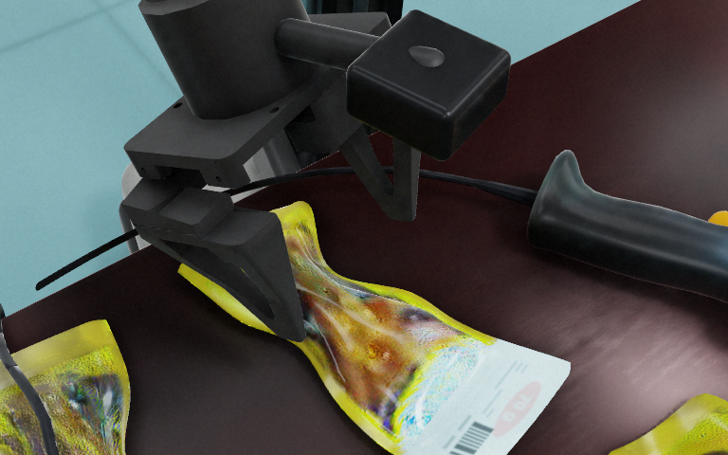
Relative to the black cable near 45,423, how far back does the handheld scanner near 688,261 sit? Give it in centimetres. 7.8
the spot at pixel 128,72 or the spot at pixel 613,154 nearer to camera spot at pixel 613,154
Next, the distance between the handheld scanner near 688,261 and the black cable near 45,423. Give it in centimetres. 29.2
Out of the spot at pixel 120,363 and the spot at pixel 432,79, which one is the farther away? spot at pixel 120,363
Who's farther from the camera here, the spot at pixel 542,15 or the spot at pixel 482,116? spot at pixel 542,15
Does the spot at pixel 467,76 lie beyond 20 centimetres of the camera? Yes or no? yes
If I drew a straight line from the spot at pixel 120,363 to the spot at pixel 432,79, how long would it be? Give it in centimetres. 21.4
